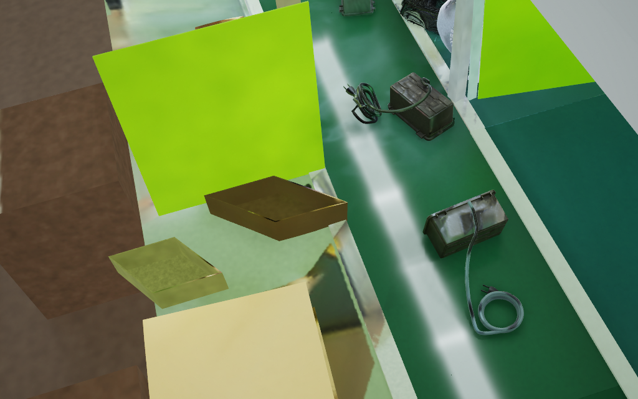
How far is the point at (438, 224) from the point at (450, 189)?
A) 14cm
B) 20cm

B) 20cm

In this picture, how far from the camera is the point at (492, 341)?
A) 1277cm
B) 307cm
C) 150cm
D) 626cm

C) 150cm

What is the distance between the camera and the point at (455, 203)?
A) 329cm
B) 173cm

B) 173cm

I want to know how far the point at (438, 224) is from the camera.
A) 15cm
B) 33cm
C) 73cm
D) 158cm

D) 158cm

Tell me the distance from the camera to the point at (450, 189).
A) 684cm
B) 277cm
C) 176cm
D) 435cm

C) 176cm

